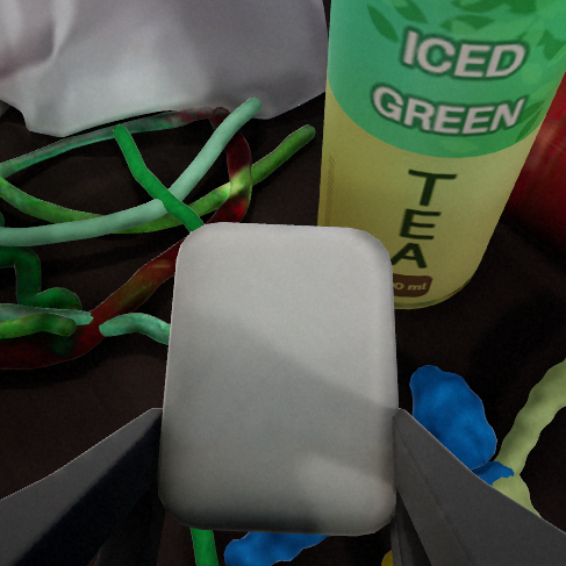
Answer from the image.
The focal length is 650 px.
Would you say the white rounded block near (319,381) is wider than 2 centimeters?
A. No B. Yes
B.
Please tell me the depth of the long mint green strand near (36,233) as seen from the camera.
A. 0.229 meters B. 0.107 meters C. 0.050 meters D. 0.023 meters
A.
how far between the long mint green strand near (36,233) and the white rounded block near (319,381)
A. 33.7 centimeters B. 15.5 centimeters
B.
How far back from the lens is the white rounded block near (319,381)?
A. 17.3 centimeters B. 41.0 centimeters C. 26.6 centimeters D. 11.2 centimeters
D.
